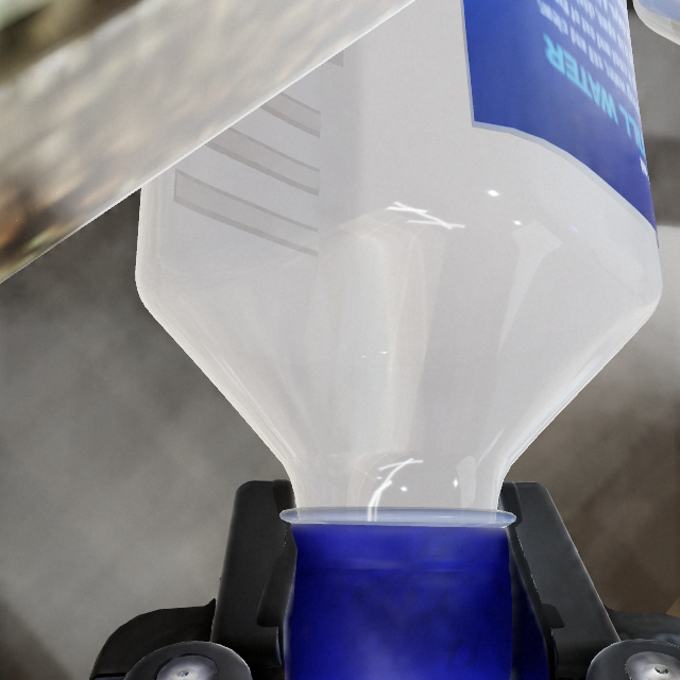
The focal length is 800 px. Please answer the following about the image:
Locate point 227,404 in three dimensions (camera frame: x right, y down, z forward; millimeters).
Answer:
(-22, 12, 156)

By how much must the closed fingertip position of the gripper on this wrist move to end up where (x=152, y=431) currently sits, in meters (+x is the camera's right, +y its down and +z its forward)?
(-0.042, -0.012, 0.035)

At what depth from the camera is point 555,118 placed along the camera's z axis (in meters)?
0.086

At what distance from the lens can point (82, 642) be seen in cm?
14.1

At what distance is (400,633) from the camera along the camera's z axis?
8.9cm

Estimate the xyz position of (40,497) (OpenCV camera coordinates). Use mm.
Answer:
(-54, 28, 144)

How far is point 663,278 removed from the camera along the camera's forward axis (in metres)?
0.189

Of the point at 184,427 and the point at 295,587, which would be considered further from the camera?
the point at 184,427

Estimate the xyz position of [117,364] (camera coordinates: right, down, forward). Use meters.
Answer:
(-0.042, 0.005, 0.152)

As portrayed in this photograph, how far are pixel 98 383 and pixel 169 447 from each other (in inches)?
0.71

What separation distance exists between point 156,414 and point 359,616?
0.074 metres

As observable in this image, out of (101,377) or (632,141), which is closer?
(632,141)

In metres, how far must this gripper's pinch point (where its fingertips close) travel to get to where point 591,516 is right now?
0.073

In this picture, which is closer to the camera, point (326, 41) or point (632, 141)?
point (326, 41)

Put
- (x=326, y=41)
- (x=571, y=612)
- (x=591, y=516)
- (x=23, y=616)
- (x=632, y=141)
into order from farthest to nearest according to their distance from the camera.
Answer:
(x=591, y=516) → (x=23, y=616) → (x=632, y=141) → (x=571, y=612) → (x=326, y=41)

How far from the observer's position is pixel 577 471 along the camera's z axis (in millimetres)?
173

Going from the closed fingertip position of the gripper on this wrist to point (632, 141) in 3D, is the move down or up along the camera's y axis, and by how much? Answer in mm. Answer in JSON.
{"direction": "up", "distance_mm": 55}

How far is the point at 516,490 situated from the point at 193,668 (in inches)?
2.11

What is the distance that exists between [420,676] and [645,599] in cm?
10.1

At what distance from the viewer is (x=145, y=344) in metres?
0.154

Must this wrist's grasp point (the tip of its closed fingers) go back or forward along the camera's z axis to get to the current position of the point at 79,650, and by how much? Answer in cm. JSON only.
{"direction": "forward", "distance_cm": 2.4}

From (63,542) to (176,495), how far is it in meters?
0.021

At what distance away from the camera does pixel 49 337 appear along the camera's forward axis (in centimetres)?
15.0

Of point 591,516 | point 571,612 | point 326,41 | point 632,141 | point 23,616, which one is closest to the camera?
point 326,41

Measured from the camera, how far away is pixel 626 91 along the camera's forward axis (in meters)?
0.107

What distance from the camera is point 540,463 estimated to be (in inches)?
6.73

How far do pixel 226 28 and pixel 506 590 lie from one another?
0.248ft
